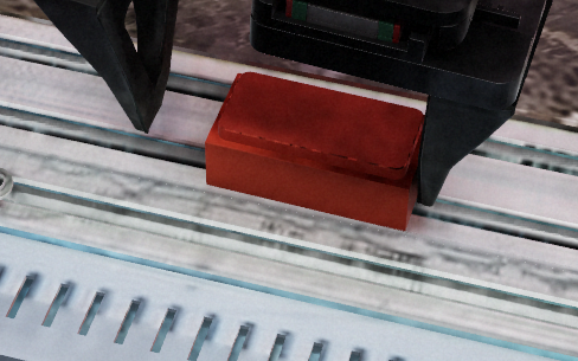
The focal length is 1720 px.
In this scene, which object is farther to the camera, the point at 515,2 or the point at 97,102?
the point at 97,102

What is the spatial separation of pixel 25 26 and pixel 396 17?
0.611 ft

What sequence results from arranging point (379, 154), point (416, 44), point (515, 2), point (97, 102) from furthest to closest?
point (97, 102) > point (379, 154) > point (515, 2) > point (416, 44)

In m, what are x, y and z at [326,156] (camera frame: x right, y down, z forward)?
(0.011, -0.007, 0.511)

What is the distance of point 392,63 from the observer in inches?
17.51

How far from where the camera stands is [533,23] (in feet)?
1.51

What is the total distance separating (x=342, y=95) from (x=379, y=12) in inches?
3.62

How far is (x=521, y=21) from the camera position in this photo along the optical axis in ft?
1.51

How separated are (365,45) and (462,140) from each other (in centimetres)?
4.5

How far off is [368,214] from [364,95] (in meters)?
0.06

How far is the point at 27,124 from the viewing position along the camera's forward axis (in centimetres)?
56.0

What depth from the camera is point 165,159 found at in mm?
552

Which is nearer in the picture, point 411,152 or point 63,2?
point 63,2

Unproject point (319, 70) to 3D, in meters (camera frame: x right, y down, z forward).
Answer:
(0.010, -0.036, 0.568)

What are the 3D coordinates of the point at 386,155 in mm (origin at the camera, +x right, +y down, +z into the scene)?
(29, -7, 509)

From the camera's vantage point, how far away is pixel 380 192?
511mm

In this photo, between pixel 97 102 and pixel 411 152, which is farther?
pixel 97 102

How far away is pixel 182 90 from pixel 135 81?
0.212ft

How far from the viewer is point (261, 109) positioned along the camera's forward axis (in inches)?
20.54

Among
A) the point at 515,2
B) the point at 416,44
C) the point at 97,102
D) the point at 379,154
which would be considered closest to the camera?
the point at 416,44

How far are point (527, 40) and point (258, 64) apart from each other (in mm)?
141

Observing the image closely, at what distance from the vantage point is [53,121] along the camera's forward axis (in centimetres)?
55.8

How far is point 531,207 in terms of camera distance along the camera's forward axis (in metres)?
0.53
